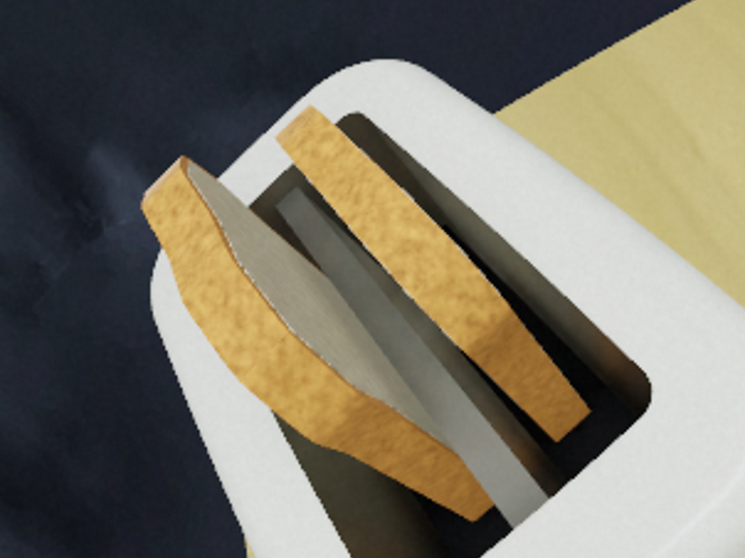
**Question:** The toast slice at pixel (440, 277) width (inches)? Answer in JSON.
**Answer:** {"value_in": 0.6}

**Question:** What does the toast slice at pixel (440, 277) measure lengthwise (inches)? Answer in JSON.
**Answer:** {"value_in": 4.6}

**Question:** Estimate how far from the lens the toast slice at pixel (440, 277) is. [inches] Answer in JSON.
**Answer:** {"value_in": 5.9}

